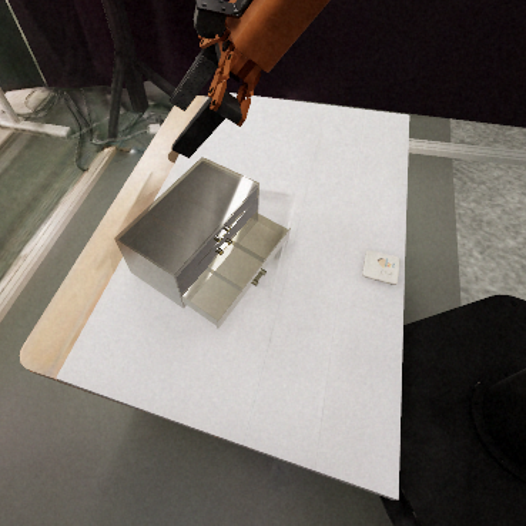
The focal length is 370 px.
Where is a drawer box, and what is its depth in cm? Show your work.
Position in the image: (225, 255)
Edges: (158, 292), (259, 182)
Span in the image = sqrt((259 - 158)^2 + (292 - 182)^2) = 149 px
Real span: about 25.3 cm
Distance from the camera = focal length * real span / span in the image = 370 * 25.3 / 149 = 62.8 cm
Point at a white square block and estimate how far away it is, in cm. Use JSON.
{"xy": [377, 271], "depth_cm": 62.6}
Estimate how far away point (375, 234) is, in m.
0.680
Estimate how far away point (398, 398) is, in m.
0.513
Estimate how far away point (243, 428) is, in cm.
50.4
